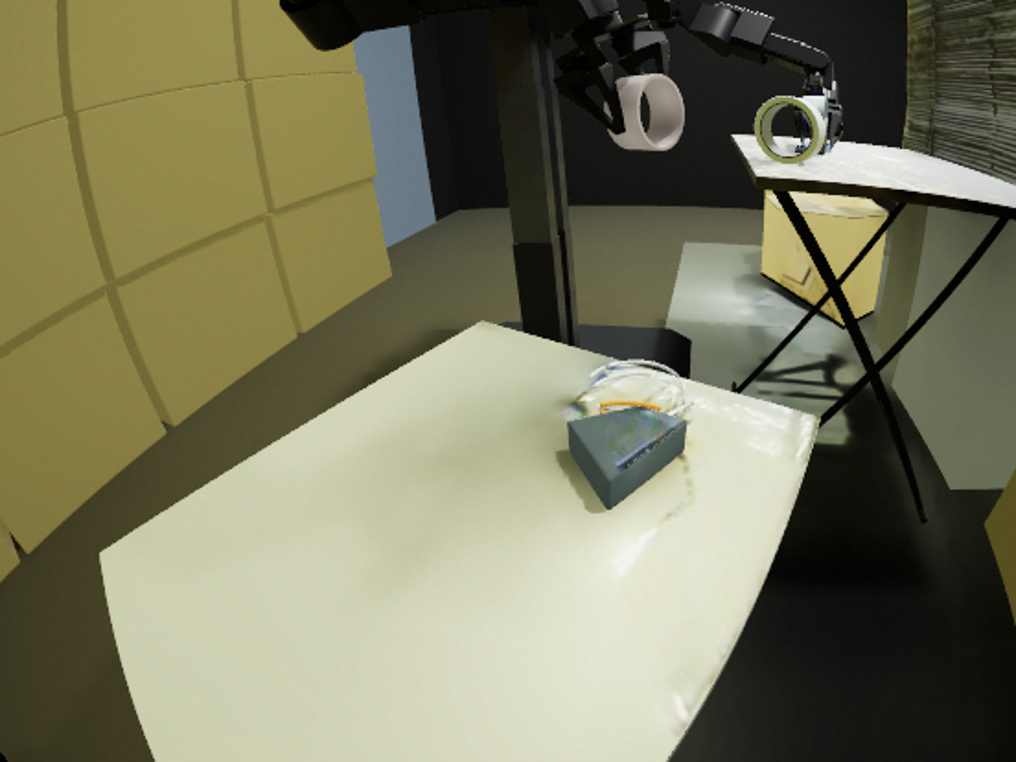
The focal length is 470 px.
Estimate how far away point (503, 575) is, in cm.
25.4
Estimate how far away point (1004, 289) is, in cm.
68.2
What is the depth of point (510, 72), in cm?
74.3
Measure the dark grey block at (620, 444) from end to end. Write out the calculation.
Physical span ≈ 7.3 cm
Edge pixels: (581, 471), (667, 414)
Span in the image = √((667 − 581)² + (471 − 414)²) = 103 px
